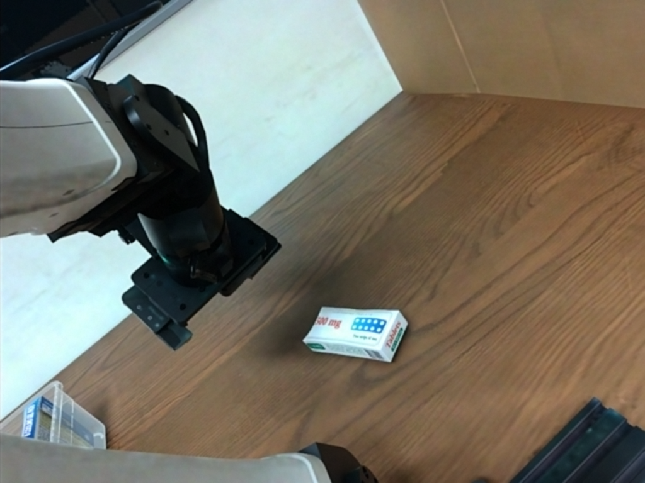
ok so the point at (155, 390) and the white box at (361, 337), which one is further away from the camera in this shot
Answer in JSON. Answer: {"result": "point at (155, 390)"}
ok so the point at (228, 183) and the point at (62, 83), which one is further away from the camera in this shot
Answer in JSON. Answer: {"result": "point at (228, 183)"}
ok so the point at (316, 138) and the point at (307, 418), which one is further away from the camera in this shot
Answer in JSON. Answer: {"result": "point at (316, 138)"}
ok so the point at (4, 49) and the point at (382, 5), which one is further away from the camera in this shot
Answer in JSON. Answer: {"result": "point at (382, 5)"}
